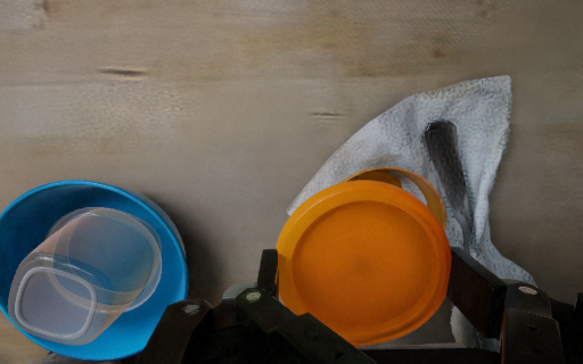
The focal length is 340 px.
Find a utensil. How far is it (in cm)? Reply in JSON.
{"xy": [438, 154], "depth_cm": 22.6}
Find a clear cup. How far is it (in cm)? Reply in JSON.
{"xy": [84, 264], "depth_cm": 17.3}
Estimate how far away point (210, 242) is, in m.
0.242
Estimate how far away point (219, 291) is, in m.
0.251
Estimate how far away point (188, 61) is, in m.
0.215
